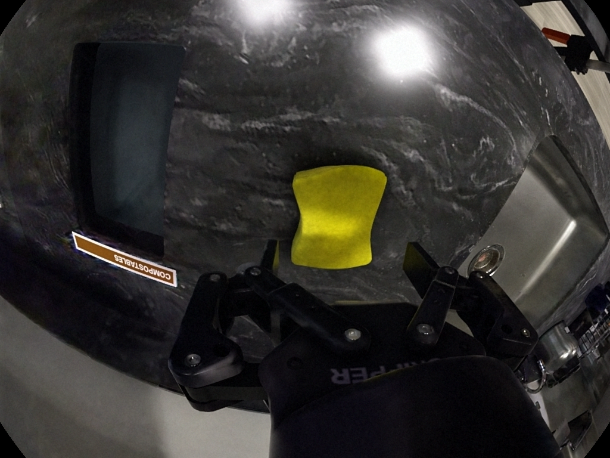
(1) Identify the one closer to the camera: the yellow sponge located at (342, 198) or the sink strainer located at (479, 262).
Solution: the yellow sponge
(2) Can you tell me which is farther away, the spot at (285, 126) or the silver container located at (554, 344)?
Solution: the silver container located at (554, 344)
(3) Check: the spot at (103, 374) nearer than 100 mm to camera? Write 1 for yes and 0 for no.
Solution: 0
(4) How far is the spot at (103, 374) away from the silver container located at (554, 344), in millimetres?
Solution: 1097 mm
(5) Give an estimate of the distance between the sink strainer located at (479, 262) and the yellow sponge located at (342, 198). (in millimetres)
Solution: 515 mm
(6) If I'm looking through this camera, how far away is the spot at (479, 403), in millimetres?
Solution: 28 mm
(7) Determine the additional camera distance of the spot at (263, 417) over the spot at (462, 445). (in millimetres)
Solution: 294 mm
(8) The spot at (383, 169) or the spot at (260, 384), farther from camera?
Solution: the spot at (383, 169)
